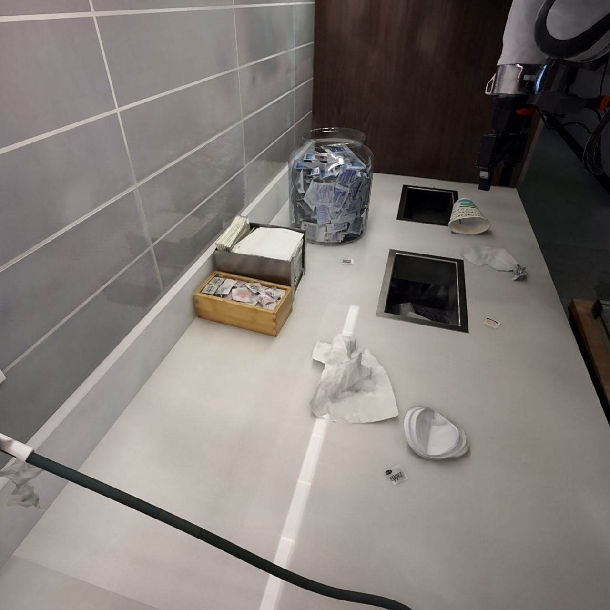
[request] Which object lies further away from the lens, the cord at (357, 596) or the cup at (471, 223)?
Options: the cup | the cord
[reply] the cup
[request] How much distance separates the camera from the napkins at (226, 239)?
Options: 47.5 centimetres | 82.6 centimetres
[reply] 82.6 centimetres
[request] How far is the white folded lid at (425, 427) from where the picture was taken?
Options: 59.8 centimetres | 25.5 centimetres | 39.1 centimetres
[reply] 59.8 centimetres
